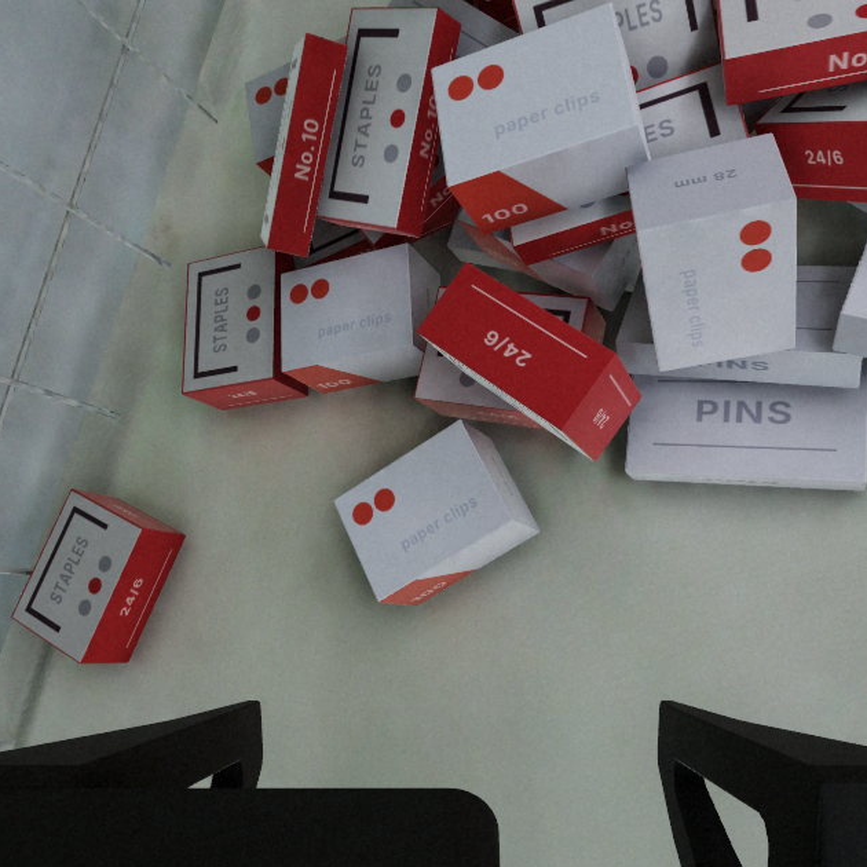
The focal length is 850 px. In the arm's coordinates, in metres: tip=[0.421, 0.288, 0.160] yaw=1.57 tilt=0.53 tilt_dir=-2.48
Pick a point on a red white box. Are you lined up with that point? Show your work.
Red white box: at (552, 350)
Going straight down, the gripper lands at: (567, 700)
Error right in the picture ≈ 0.013 m
Error up in the picture ≈ 0.093 m
Picture right, in the arm's axes = (cos(yaw), sin(yaw)) = (cos(1.57), sin(1.57)) = (0.001, 1.000)
Picture up, in the arm's axes = (-sin(yaw), cos(yaw)) = (-1.000, 0.001)
Move = error right × picture right + error up × picture up = 0.013 × (0.001, 1.000) + 0.093 × (-1.000, 0.001) = (-0.093, 0.013) m
Goal = tip + move = (0.421, 0.288) + (-0.093, 0.013) = (0.328, 0.301) m
Distance to move = √((-0.093)² + 0.013²) = 0.094 m
Lined up (within 0.02 m)? 0.094 ≥ 0.02, so no
